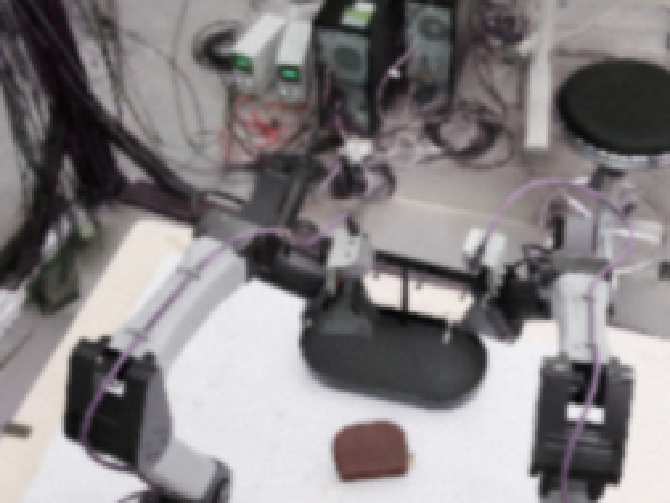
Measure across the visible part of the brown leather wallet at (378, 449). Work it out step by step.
True size ~ 11.1 cm
Opposite edges: (331, 454), (407, 446)
Apparent size = sqrt((407 - 331)**2 + (454 - 446)**2) = 76 px
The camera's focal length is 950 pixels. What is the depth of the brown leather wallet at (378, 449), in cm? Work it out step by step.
Distance = focal length * true size / apparent size = 950 * 11.1 / 76 = 138.8 cm
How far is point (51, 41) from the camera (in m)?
2.162
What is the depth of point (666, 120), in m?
2.015
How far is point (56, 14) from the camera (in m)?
2.149
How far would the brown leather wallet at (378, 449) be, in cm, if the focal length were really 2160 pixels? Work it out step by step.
Distance = focal length * true size / apparent size = 2160 * 11.1 / 76 = 315.5 cm
